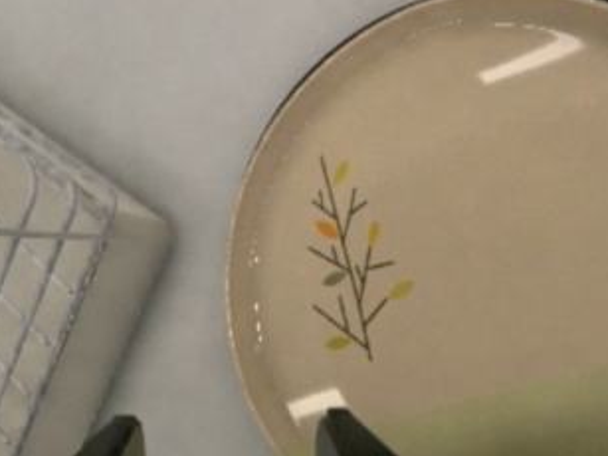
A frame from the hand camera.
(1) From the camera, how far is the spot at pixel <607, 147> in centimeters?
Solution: In camera coordinates, the spot at pixel <607, 147> has a depth of 25.0 centimetres.
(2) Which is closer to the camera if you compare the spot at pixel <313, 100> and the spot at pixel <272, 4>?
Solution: Of the spot at pixel <313, 100> and the spot at pixel <272, 4>, the lower depth value goes to the spot at pixel <313, 100>.
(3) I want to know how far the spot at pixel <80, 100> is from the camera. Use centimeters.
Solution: The spot at pixel <80, 100> has a depth from the camera of 44.4 centimetres.
